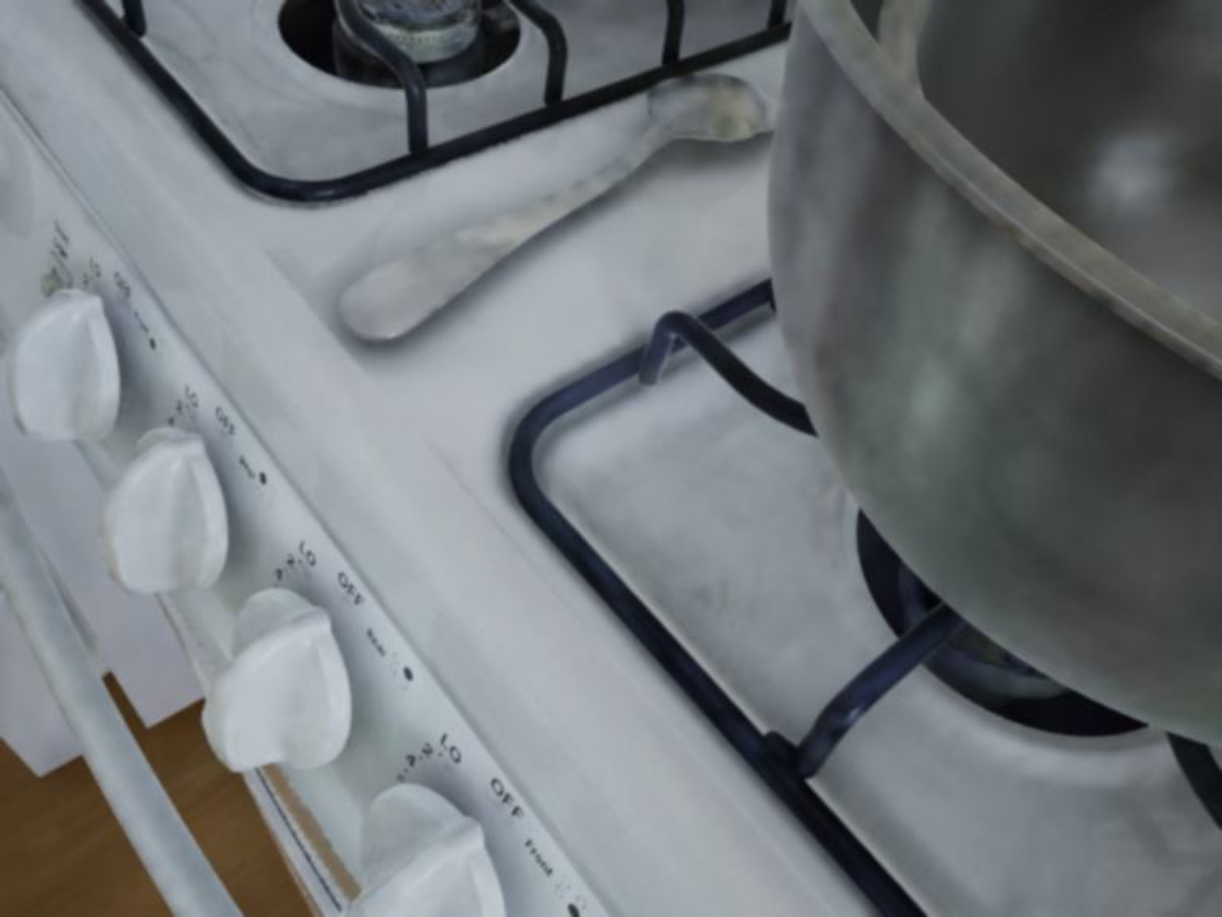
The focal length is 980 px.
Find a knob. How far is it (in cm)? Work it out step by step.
Position in the image: (53, 387)
Opposite edges: (61, 289), (61, 438)
Size in pixels = 438 - 289 = 149 px
True size ≈ 5.0 cm
Distance = focal length · true size / size in pixels = 980 · 5.0 / 149 = 32.9 cm
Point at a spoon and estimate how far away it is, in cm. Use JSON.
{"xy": [745, 112], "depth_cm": 34.0}
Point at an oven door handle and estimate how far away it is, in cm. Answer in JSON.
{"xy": [107, 729], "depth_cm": 35.1}
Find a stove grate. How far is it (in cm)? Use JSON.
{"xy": [743, 736], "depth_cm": 21.6}
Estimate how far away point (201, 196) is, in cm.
30.4
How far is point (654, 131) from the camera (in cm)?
33.2
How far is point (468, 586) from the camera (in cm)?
23.5
